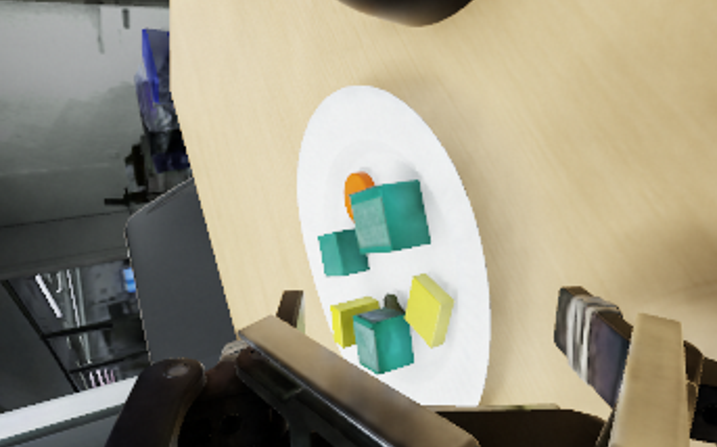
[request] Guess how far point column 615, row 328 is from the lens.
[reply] Looks like 0.129 m.
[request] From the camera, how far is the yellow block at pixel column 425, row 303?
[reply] Roughly 0.264 m.
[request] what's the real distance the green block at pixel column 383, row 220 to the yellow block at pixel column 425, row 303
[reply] Just about 0.053 m.
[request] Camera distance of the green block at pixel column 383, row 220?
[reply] Maybe 0.256 m.
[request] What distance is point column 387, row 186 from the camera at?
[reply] About 0.257 m.
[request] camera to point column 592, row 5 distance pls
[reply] About 0.166 m from the camera.
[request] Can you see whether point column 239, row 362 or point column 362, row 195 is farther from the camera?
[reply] Point column 362, row 195 is the more distant one.
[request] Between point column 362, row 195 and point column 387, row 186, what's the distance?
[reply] My estimate is 0.021 m.
